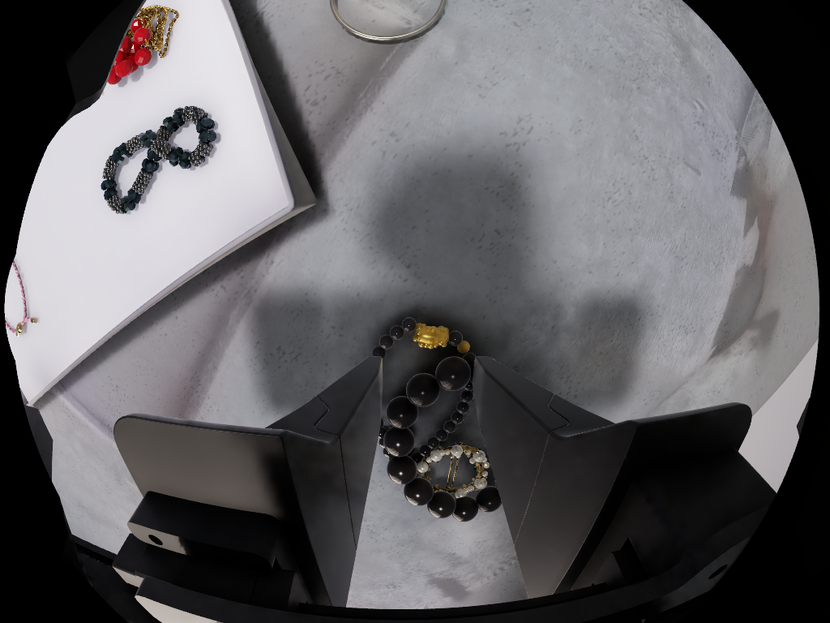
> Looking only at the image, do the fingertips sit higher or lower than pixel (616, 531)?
higher
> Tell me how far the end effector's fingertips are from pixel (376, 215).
approx. 7 cm
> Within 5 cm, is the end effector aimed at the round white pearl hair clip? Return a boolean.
false
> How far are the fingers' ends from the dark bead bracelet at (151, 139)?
approx. 15 cm
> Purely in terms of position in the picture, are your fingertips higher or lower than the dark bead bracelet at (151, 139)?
lower
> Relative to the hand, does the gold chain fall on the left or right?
left
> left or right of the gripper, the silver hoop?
left
